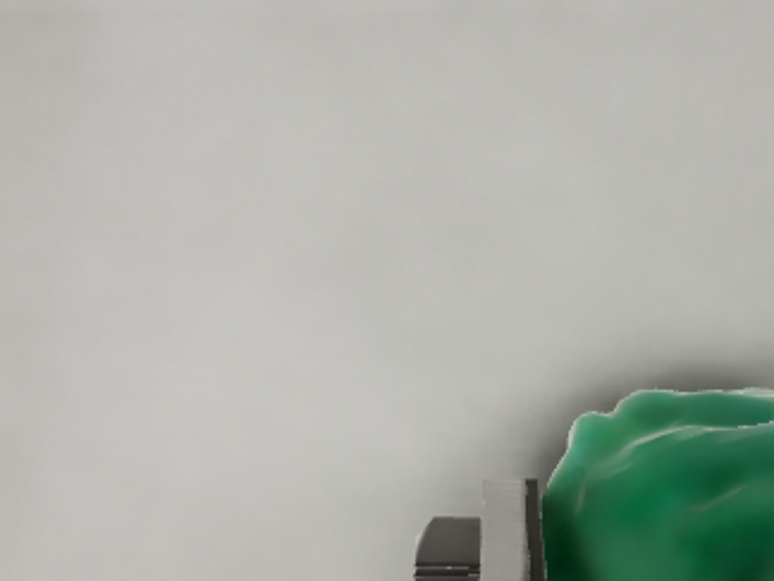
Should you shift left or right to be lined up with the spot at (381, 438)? left
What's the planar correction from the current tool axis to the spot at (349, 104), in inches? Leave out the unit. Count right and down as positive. [-1.7, -2.0]
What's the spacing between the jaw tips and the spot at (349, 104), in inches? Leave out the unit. 2.7
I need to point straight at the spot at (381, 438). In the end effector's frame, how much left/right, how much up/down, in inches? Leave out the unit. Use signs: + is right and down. [-1.6, -0.4]
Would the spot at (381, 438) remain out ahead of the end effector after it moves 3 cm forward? No.
